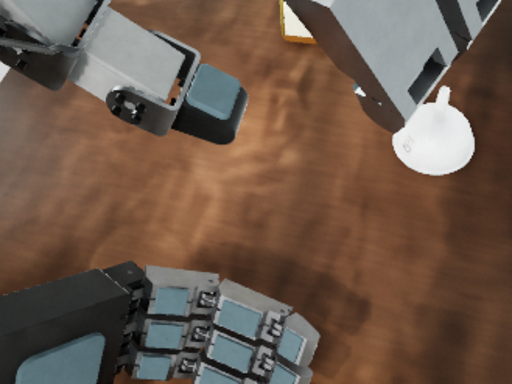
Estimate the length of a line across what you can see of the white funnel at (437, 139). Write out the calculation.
Real size ≈ 7.3 cm
Edge pixels: (410, 167), (462, 115)
Size in the image = sqrt((462 - 410)^2 + (167 - 115)^2) = 74 px
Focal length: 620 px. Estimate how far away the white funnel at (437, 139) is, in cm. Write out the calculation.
Depth = focal length * real size / size in the image = 620 * 7.3 / 74 = 61.2 cm
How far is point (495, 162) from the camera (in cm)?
62.7
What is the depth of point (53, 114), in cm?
68.1
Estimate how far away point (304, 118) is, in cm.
66.5
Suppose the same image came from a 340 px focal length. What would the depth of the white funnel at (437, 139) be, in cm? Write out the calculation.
Depth = focal length * real size / size in the image = 340 * 7.3 / 74 = 33.5 cm
